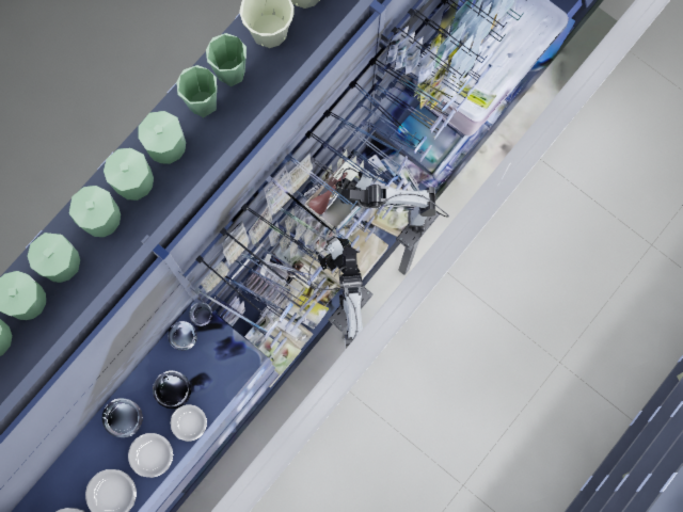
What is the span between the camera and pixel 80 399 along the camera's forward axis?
13.752ft

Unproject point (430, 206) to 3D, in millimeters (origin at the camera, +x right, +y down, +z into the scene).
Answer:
(348, -194, 4203)

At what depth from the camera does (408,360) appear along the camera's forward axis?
551.1 centimetres

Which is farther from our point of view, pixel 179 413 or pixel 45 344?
pixel 179 413

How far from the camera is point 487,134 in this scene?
18.522 feet

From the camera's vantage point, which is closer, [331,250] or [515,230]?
[331,250]

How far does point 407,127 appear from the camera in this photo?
533.0 centimetres

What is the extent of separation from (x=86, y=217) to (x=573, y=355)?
2707 millimetres

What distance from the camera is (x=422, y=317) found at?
18.234 ft

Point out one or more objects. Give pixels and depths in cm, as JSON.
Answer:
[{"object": "steel bowl", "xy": [181, 339], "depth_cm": 457.9}, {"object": "storage box", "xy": [456, 122], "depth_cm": 519.8}]

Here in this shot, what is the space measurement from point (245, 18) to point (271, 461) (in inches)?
86.20

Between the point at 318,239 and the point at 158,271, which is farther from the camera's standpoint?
the point at 318,239

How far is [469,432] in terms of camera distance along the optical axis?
17.837 ft

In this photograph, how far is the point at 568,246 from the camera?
18.512 ft

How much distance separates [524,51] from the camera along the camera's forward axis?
5.057 m

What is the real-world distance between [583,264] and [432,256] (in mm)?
3134

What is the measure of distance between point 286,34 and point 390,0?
47.0 cm

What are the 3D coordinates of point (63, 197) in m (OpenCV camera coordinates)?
(-1.464, -0.306, 5.674)
